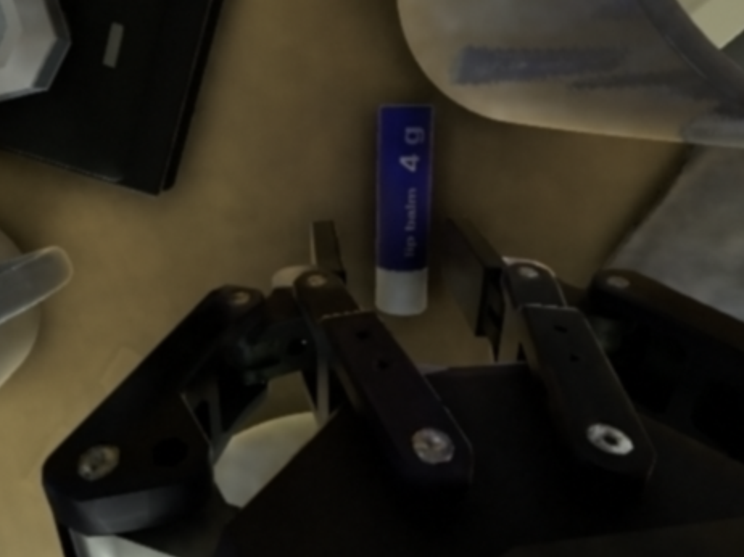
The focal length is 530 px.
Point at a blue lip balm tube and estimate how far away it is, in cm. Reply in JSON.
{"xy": [403, 161], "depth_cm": 16.1}
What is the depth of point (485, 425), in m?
0.084
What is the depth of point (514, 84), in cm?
10.3
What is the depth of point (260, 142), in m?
0.177
